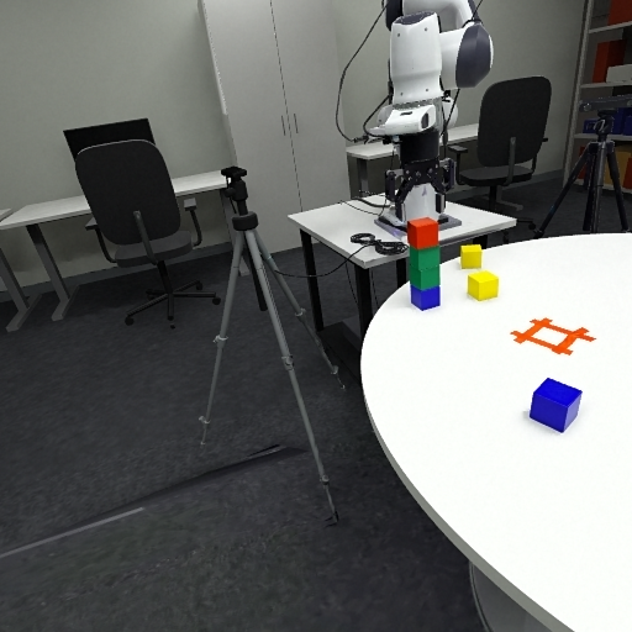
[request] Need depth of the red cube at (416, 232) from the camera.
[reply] 858 mm
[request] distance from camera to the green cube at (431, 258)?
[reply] 897 mm
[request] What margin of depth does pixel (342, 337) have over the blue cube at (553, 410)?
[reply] 1509 mm
